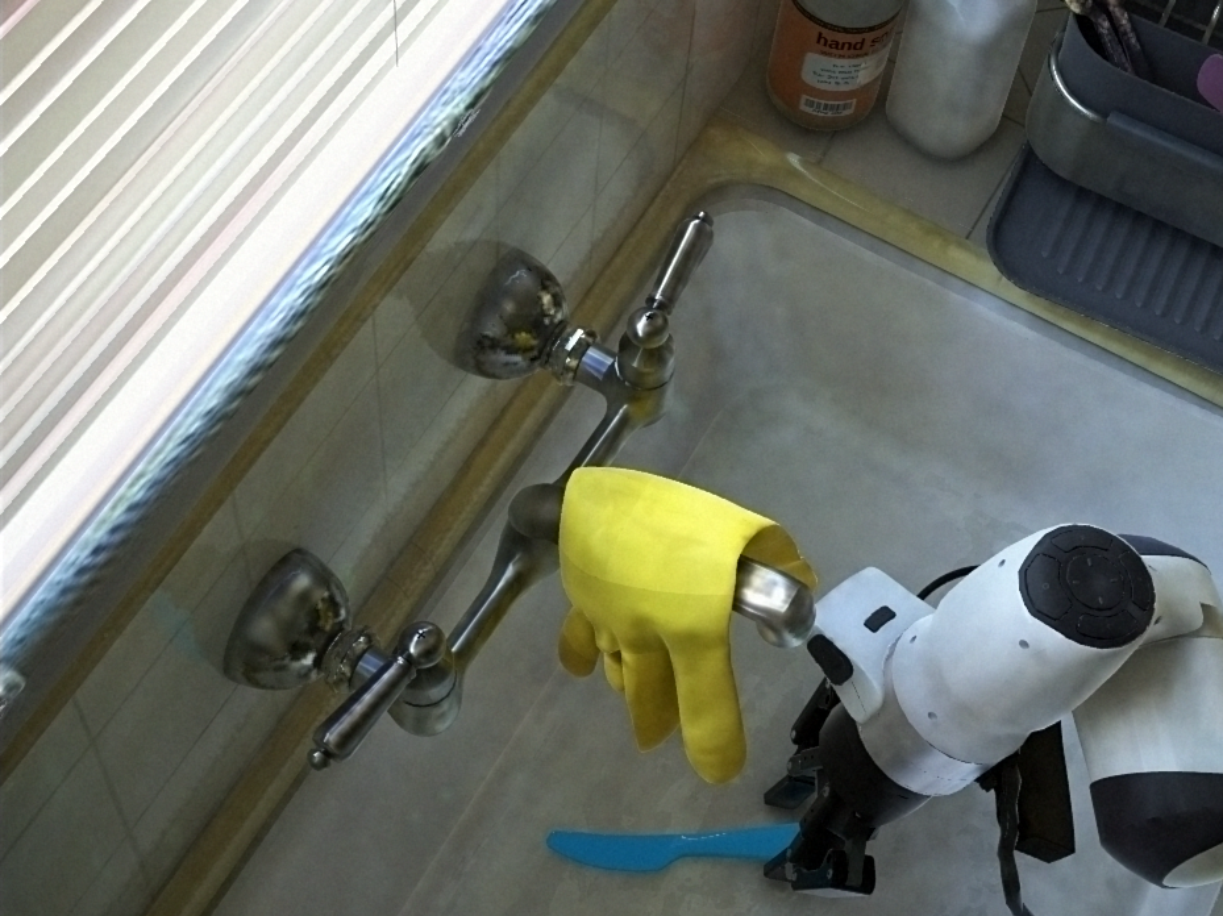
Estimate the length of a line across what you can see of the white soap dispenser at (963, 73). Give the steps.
True span ≈ 7.5 cm
Edges: (896, 58), (1011, 85)
Apparent span = sqrt((1011 - 896)^2 + (85 - 58)^2) = 118 px
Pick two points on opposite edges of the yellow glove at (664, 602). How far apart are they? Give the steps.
True span ≈ 11.0 cm
Edges: (626, 697), (709, 492)
Apparent span = sqrt((709 - 626)^2 + (697 - 492)^2) = 221 px
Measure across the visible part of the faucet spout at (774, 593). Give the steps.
True span ≈ 3.1 cm
Edges: (758, 632), (784, 572)
Apparent span = sqrt((784 - 758)^2 + (632 - 572)^2) = 65 px
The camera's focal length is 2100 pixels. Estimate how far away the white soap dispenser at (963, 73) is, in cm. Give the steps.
Distance = focal length * true span / apparent span = 2100 * 7.5 / 118 = 133.5 cm
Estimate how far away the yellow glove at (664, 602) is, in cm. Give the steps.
Distance = focal length * true span / apparent span = 2100 * 11.0 / 221 = 104.5 cm
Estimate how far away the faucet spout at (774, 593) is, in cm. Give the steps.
Distance = focal length * true span / apparent span = 2100 * 3.1 / 65 = 100.2 cm
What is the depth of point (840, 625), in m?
1.144
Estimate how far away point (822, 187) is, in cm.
135.1
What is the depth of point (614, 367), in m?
1.093
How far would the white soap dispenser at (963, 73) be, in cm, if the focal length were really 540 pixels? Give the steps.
Distance = focal length * true span / apparent span = 540 * 7.5 / 118 = 34.3 cm
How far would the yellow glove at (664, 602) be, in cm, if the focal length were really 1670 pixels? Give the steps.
Distance = focal length * true span / apparent span = 1670 * 11.0 / 221 = 83.1 cm
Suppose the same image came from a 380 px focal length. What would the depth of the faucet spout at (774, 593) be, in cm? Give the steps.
Distance = focal length * true span / apparent span = 380 * 3.1 / 65 = 18.1 cm
